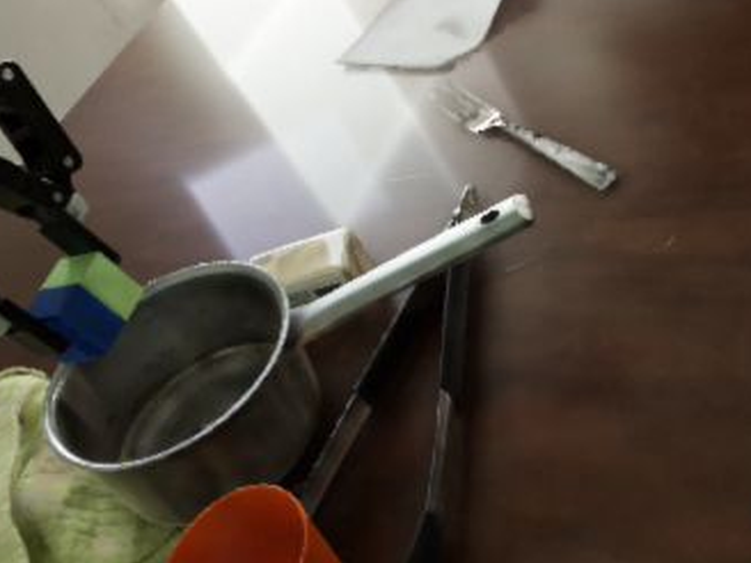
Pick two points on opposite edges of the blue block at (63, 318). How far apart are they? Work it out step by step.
Physical size ≈ 4.5 cm
Endpoints: (36, 295), (106, 354)
Apparent size = sqrt((106 - 36)^2 + (354 - 295)^2) = 92 px
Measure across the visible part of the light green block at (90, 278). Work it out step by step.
Physical size ≈ 4.4 cm
Endpoints: (55, 265), (141, 297)
Apparent size = sqrt((141 - 55)^2 + (297 - 265)^2) = 92 px
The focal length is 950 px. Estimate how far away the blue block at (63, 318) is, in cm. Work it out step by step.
Depth = focal length * physical size / apparent size = 950 * 4.5 / 92 = 46.5 cm
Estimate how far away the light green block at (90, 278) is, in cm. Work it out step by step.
Depth = focal length * physical size / apparent size = 950 * 4.4 / 92 = 45.4 cm
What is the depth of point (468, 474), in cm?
51.0
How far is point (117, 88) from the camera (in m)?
1.11
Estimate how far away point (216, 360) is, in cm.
64.4
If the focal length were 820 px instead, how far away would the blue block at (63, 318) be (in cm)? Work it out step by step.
Depth = focal length * physical size / apparent size = 820 * 4.5 / 92 = 40.1 cm
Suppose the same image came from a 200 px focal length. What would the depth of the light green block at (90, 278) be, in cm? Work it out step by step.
Depth = focal length * physical size / apparent size = 200 * 4.4 / 92 = 9.6 cm
